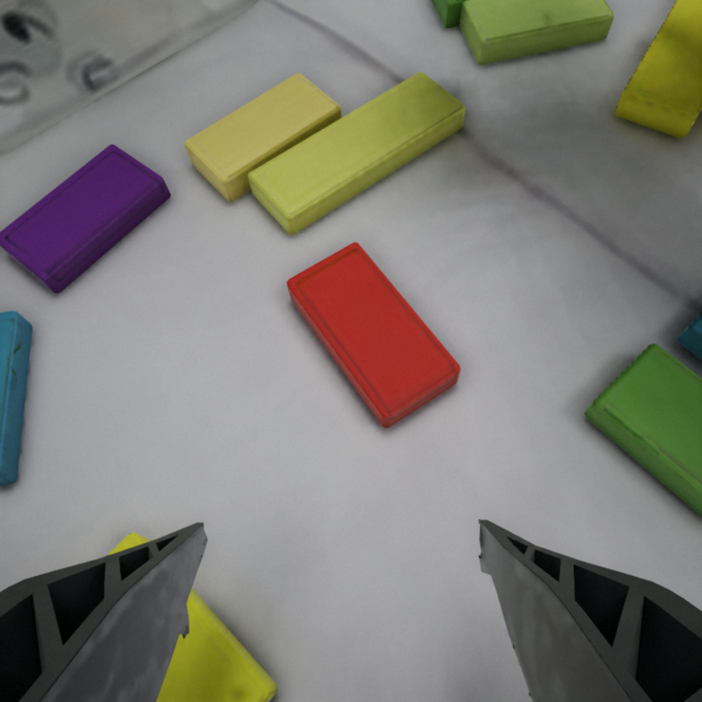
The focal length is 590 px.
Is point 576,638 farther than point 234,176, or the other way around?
point 234,176

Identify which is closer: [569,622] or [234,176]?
[569,622]

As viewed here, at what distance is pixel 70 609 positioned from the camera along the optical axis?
8.6cm

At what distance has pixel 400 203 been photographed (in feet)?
0.770

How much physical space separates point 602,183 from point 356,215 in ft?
0.324

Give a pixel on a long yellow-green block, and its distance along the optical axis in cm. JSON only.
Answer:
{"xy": [293, 183], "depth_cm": 22.7}

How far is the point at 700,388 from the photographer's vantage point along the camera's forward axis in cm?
18.1

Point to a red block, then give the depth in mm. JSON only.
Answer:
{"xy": [414, 369], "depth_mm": 188}

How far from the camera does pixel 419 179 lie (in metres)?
0.240

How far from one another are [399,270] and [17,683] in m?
0.173

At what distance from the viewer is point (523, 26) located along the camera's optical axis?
0.849 ft

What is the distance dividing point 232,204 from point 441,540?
15.2cm

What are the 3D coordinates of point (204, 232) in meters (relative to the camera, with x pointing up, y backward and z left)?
(0.047, -0.234, 0.058)

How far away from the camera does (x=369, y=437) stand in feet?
0.631

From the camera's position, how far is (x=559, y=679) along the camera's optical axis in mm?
78

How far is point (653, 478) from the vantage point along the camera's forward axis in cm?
18.1

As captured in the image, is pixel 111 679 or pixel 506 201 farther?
pixel 506 201

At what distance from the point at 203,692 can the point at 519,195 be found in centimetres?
20.1

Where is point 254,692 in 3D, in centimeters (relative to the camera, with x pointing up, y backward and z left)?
(-8.8, -15.1, 2.5)

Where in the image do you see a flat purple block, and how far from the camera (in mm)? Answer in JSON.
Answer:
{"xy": [80, 208], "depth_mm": 228}
